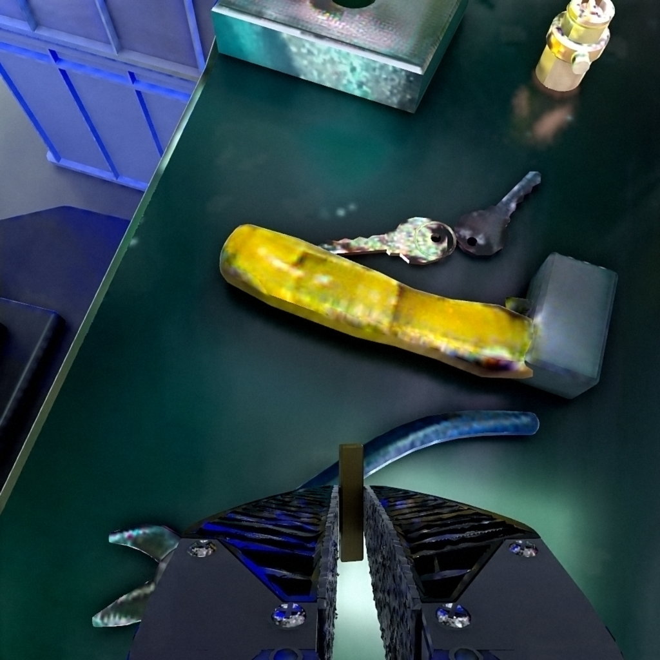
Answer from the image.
To line the tool tip up with the lock cylinder, do you move up or down in the image?
Answer: To point right at the lock cylinder, the image-frame shift for the gripper is up.
How deep is the lock cylinder relative to the fingertips, in the gripper's pointing direction?
Answer: Counting only the direction the gripper points, the lock cylinder is ahead of the jaw tips by 0.11 m.
Determine the left-right offset of the blue handled pliers near 516,421 from the fingertips.
Answer: The TCP must translate sideways to align with the blue handled pliers near 516,421, by 0.06 m to the right.
What lateral and vertical jog brings the TCP onto the line toward the yellow handled mallet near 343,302?
Answer: In the wrist camera view, aligning the jaws with the yellow handled mallet takes a move of 0.00 m to the left and 0.05 m up.
How far do you have to raise or lower the gripper, in its own frame, to point straight at the blue handled pliers near 516,421?
Answer: In the tool frame, the up-or-down offset from the tool line to the blue handled pliers near 516,421 is 0.01 m up.
